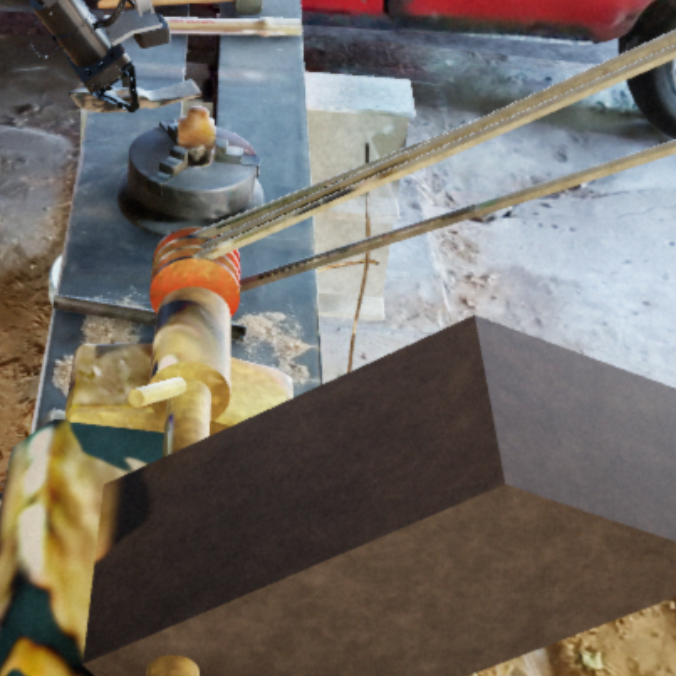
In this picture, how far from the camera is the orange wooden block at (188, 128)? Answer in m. 2.23
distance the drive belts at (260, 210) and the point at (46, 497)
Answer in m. 0.36
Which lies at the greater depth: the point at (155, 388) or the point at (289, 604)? point at (155, 388)
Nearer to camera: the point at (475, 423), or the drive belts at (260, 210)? point at (475, 423)
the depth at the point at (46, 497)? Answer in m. 1.43
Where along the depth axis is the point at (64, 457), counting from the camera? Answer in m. 1.48
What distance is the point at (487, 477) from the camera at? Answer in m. 1.14
